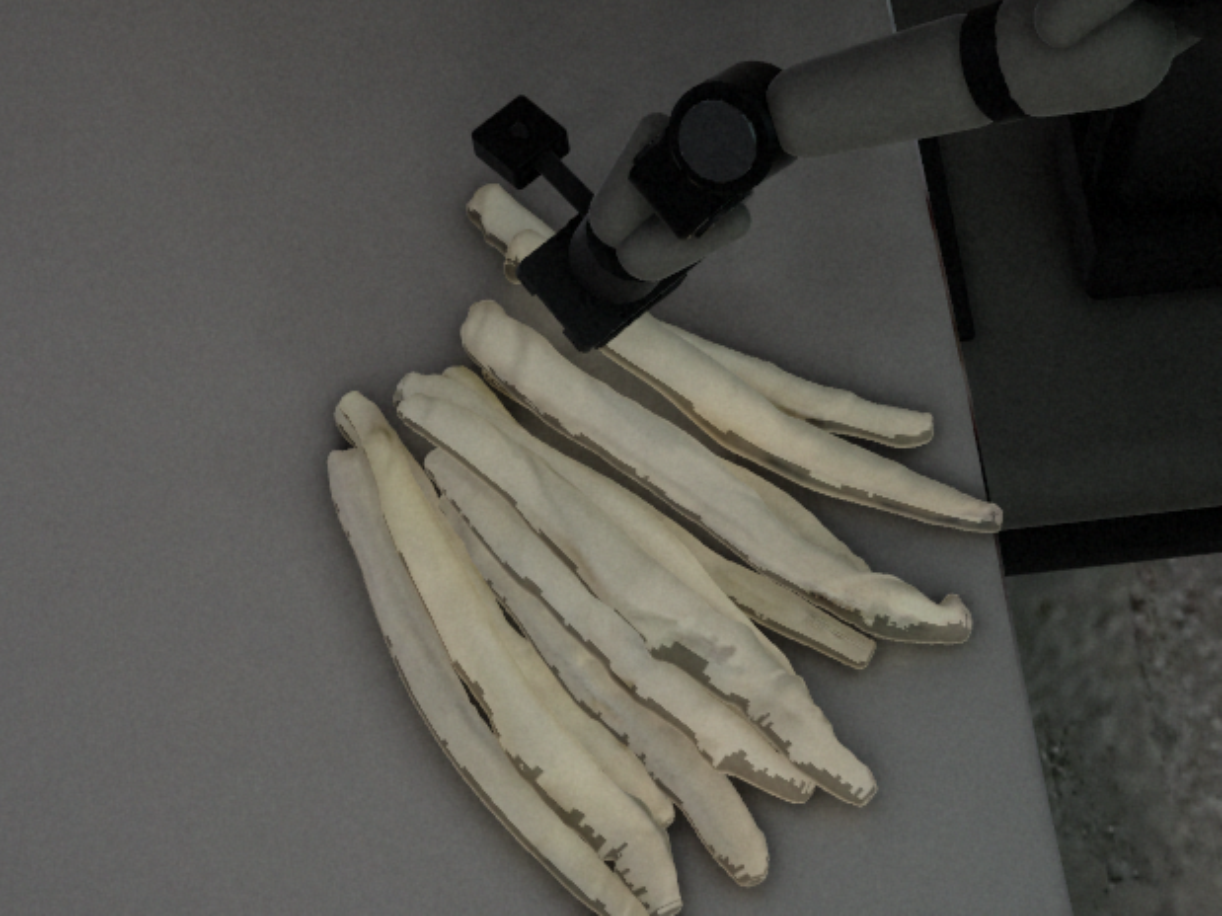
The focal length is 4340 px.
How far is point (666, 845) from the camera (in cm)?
246.3
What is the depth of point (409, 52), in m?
2.716
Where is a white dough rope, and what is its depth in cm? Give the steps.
Pixel: (759, 768)
Edge pixels: (424, 468), (788, 801)
Size in the image = √((788 - 424)² + (801 - 468)²) = 493 px
True size ≈ 29.2 cm
Depth = focal length × true size / size in the image = 4340 × 29.2 / 493 = 257.1 cm
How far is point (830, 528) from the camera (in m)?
2.573
